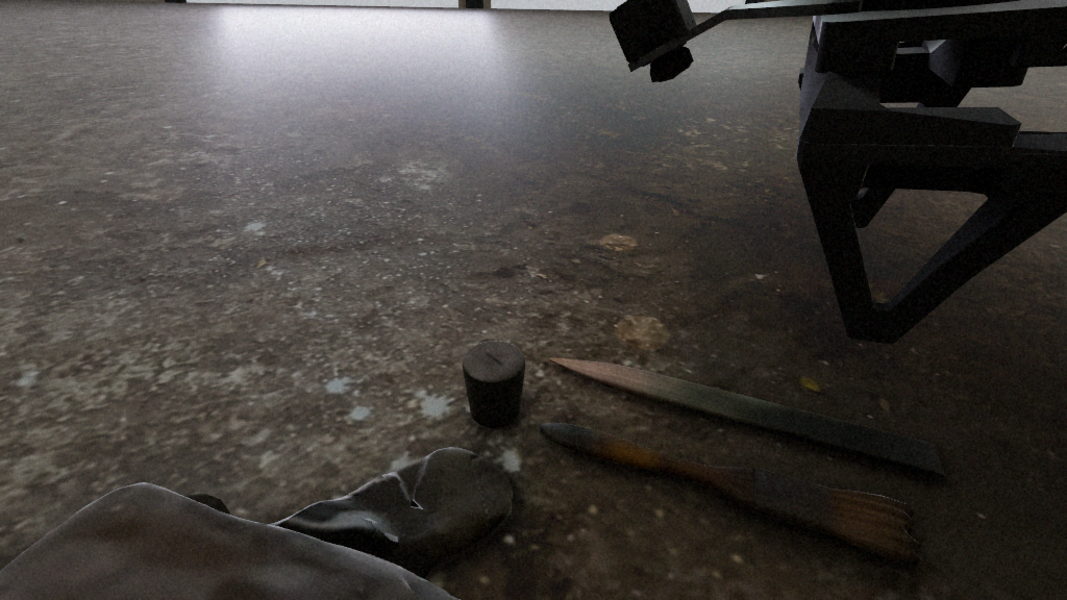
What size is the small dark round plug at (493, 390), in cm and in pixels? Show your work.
Actual size: about 4.9 cm
Opposite edges: (493, 340), (493, 428)
Apparent size = 428 - 340 = 88 px
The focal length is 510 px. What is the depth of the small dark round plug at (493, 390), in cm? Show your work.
Depth = focal length * actual size / apparent size = 510 * 4.9 / 88 = 28.4 cm
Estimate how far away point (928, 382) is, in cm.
32.8
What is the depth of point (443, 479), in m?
0.249
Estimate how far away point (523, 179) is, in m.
0.604
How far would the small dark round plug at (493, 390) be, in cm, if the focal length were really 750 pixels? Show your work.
Depth = focal length * actual size / apparent size = 750 * 4.9 / 88 = 41.8 cm
